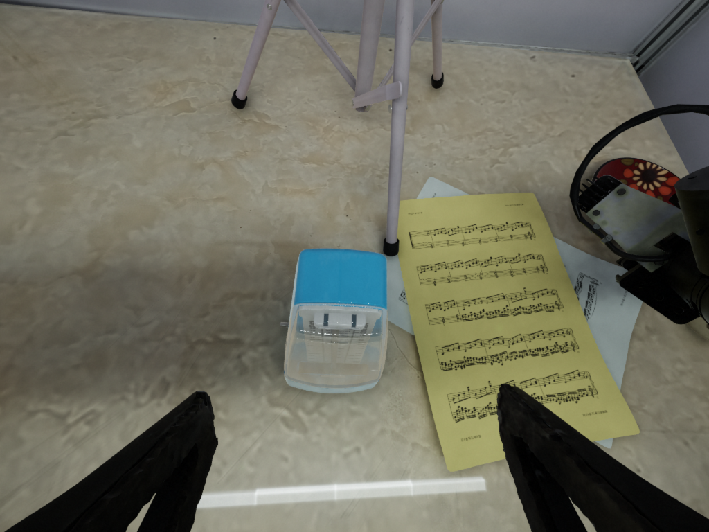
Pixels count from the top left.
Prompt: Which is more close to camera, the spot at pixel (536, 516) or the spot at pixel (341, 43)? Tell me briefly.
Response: Going with the spot at pixel (536, 516).

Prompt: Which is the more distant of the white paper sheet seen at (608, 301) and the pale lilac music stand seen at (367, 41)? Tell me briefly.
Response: Farther: the white paper sheet

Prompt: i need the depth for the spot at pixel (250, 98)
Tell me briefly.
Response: Its depth is about 16 in.

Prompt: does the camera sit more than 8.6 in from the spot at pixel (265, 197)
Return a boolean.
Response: true

